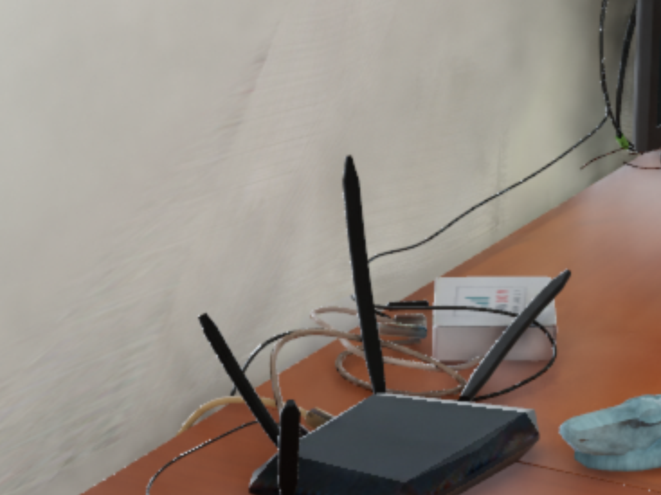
distance camera to the black router seen at (355,463): 1.32 meters.
point-to-point distance point (588,398)–the black router seen at (355,463): 0.23 meters.
proximity winner point (460,161) vs point (588,398): Point (588,398).
direct distance point (407,143)–point (206,130): 0.28 meters.
